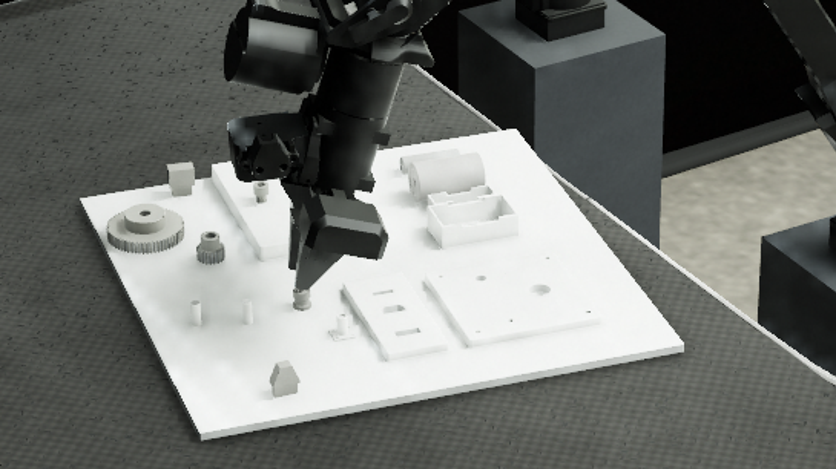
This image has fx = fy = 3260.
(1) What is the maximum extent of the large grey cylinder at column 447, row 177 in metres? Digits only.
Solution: 0.06
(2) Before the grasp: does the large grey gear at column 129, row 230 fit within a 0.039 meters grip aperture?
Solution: No.
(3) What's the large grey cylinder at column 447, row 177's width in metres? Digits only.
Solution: 0.03
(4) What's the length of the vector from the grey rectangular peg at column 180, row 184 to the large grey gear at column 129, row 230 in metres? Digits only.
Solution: 0.08
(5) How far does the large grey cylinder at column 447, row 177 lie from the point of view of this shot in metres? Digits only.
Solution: 2.68
